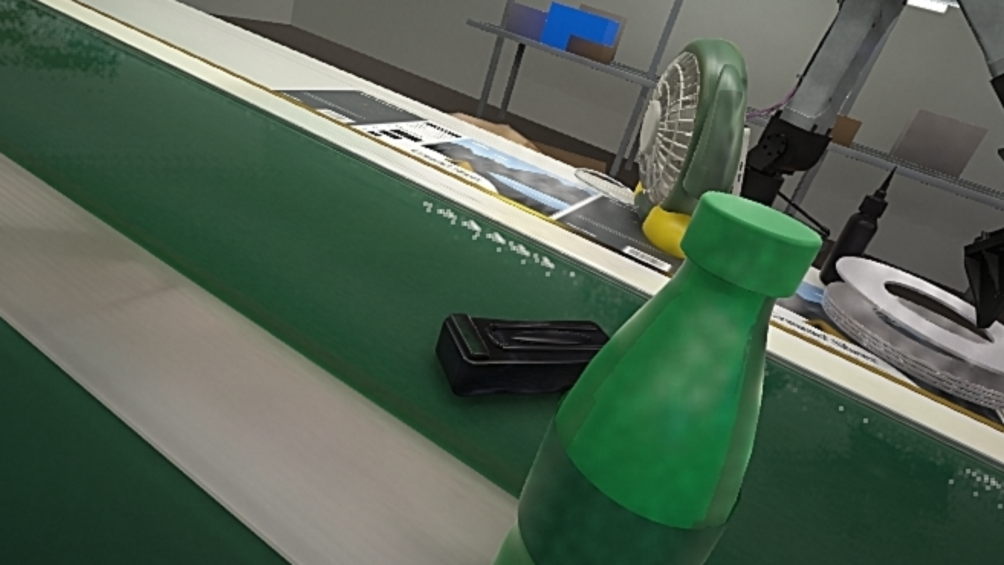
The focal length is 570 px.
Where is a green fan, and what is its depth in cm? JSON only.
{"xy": [703, 90], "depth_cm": 59.0}
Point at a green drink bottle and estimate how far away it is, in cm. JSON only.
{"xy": [619, 538], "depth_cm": 14.6}
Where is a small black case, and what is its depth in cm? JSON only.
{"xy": [489, 356], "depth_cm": 31.1}
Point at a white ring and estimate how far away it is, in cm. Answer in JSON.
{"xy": [998, 361], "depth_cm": 50.6}
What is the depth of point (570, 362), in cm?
33.5
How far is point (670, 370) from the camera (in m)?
0.140
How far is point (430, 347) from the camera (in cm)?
35.1
